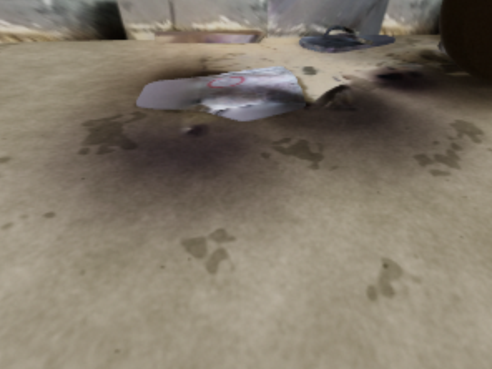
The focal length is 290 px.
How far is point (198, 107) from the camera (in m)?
0.584
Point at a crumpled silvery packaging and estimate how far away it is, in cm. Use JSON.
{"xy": [255, 87], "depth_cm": 64.4}
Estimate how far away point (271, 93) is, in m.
0.620
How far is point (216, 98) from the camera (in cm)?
61.0
